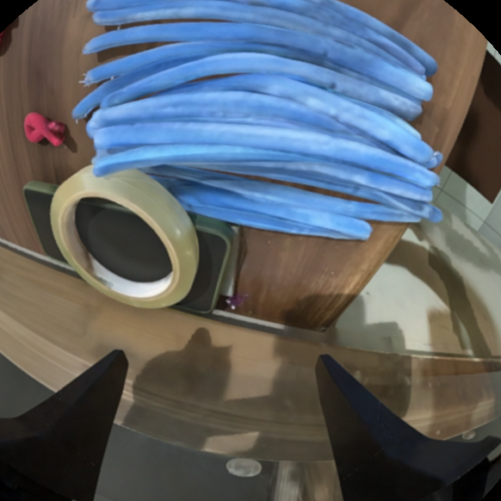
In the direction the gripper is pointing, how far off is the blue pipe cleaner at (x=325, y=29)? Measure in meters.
Around 0.013 m
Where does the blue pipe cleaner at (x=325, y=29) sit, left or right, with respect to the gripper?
Right
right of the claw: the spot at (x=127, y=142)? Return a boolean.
False
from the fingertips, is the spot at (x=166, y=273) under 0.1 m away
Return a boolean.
True
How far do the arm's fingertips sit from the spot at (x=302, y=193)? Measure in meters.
Around 0.085 m
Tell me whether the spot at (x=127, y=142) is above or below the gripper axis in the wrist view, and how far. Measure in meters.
Up: 0.090 m
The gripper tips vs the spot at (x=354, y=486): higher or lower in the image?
Higher
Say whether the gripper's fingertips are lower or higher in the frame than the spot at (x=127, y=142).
Lower
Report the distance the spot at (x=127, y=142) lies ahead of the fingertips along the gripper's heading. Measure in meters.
Around 0.022 m
